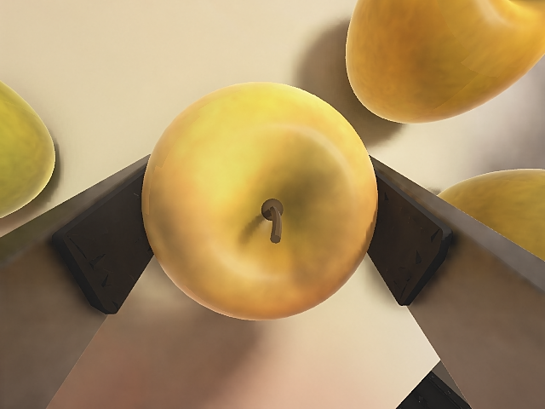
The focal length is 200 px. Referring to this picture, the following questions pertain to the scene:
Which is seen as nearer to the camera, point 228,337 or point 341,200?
point 341,200

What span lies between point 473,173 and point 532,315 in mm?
167

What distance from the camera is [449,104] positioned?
0.273ft

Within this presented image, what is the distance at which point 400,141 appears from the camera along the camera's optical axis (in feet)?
0.440

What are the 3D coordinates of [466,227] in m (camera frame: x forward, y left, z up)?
(0.037, -0.036, -0.004)

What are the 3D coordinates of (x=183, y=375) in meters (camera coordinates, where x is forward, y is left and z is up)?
(0.117, 0.052, -0.099)

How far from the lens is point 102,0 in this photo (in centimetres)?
10.1

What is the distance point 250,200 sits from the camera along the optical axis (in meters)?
0.051

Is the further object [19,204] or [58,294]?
[19,204]

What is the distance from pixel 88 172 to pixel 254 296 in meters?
0.113

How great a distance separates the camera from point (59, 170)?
0.331ft

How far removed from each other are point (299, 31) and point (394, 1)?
62mm

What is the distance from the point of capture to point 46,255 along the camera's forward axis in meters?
0.034

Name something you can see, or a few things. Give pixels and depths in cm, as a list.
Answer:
- yellow apple (288, 215): 5.4 cm

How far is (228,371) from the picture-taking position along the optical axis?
0.398 ft

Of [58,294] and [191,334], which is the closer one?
[58,294]

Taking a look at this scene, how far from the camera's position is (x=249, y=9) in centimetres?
11.3

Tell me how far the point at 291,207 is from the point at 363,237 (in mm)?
19
